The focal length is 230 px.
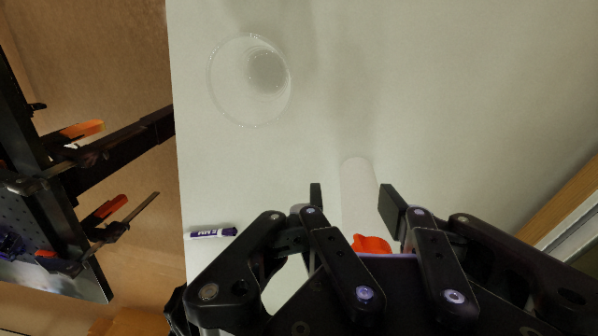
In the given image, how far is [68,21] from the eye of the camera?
1.038m

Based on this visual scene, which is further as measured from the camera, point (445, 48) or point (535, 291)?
point (445, 48)

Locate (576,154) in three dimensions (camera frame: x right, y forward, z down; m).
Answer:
(0.379, 0.316, -0.018)

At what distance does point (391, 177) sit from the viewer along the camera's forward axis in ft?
1.213

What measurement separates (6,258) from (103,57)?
1037mm

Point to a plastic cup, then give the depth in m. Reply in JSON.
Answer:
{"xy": [251, 85], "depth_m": 0.322}

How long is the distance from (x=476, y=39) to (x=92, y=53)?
1501mm

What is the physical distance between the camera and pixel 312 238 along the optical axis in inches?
3.83

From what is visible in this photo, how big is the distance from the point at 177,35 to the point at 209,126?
12.6 cm

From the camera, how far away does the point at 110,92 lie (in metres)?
1.188

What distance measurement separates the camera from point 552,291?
0.236 feet

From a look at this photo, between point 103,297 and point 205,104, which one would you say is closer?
point 205,104

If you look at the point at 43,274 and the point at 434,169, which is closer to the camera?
the point at 434,169

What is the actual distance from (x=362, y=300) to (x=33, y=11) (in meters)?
1.715

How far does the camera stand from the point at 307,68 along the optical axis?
0.994 feet

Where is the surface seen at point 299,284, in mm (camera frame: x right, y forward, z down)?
(1, 543, 272)

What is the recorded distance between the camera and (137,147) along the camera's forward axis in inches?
25.01

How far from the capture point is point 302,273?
20.47 inches
